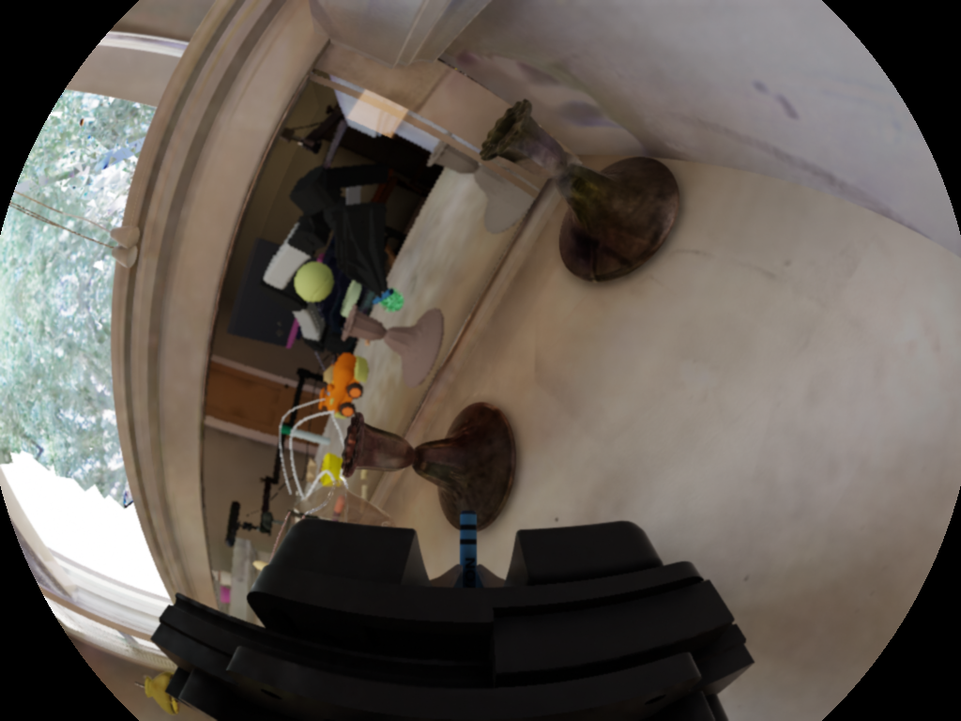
<question>In the end effector frame, what up/down move lines me up with the dark candlestick holder located at x=488, y=469?</question>
<answer>up 0.8 centimeters</answer>
<question>In the end effector frame, what up/down move lines me up with the candlestick located at x=593, y=226?
[a] down 15.5 centimeters [b] up 15.5 centimeters</question>
<answer>[b] up 15.5 centimeters</answer>
<question>After a 6 centimeters push forward along its pointing axis, is the end effector still shy of the candlestick located at x=593, y=226?
[a] Yes [b] No</question>
<answer>[a] Yes</answer>
<question>which way to nudge the arm for the candlestick located at x=593, y=226, left or right
[a] right [b] left</question>
<answer>[a] right</answer>
<question>would 6 centimeters of forward travel leave the gripper short of the dark candlestick holder located at x=488, y=469
[a] No [b] Yes</question>
<answer>[b] Yes</answer>
<question>What left-right shift would put the TCP in line with the dark candlestick holder located at x=488, y=469?</question>
<answer>right 1.2 centimeters</answer>
